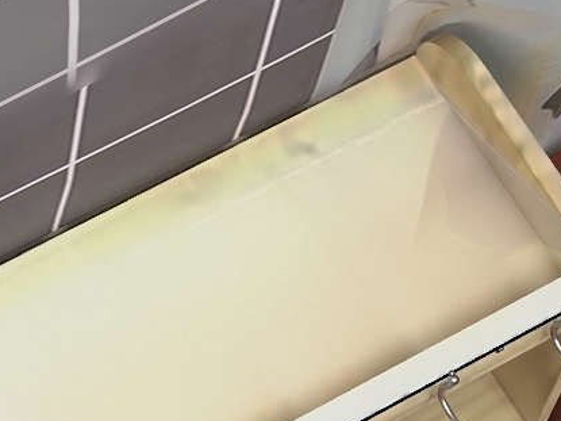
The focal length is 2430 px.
Q1. Checking: how far is pixel (300,176) from the light wooden rack at pixel (387,307)?
a) 0.05 metres b) 0.10 metres
A1. b) 0.10 metres

Q2. From the camera, how far is the light wooden rack at pixel (387,307)?
a) 3.11 metres b) 1.45 metres c) 6.66 metres d) 0.68 metres
A2. b) 1.45 metres

Q3. How far away from the viewer does pixel (430,352) sit?
a) 0.89 metres b) 1.38 metres c) 0.58 metres
A3. b) 1.38 metres

Q4. From pixel (164,318), how far is pixel (430,352)?
a) 0.16 metres b) 0.35 metres c) 0.08 metres
A4. a) 0.16 metres

Q5. How far apart, point to point, are pixel (280,229) and pixel (487,167)?
a) 0.25 metres b) 0.13 metres
A5. b) 0.13 metres

Q6. Camera distance of pixel (164,318)?
a) 1.44 metres b) 0.51 metres c) 0.86 metres d) 2.41 metres
A6. a) 1.44 metres

Q7. distance pixel (244,282) and pixel (169,186)
a) 0.03 metres b) 0.05 metres c) 0.13 metres d) 0.08 metres
A7. d) 0.08 metres

Q8. Give me the range from the camera to pixel (300,176).
a) 1.48 metres b) 5.01 metres c) 2.72 metres
A8. a) 1.48 metres

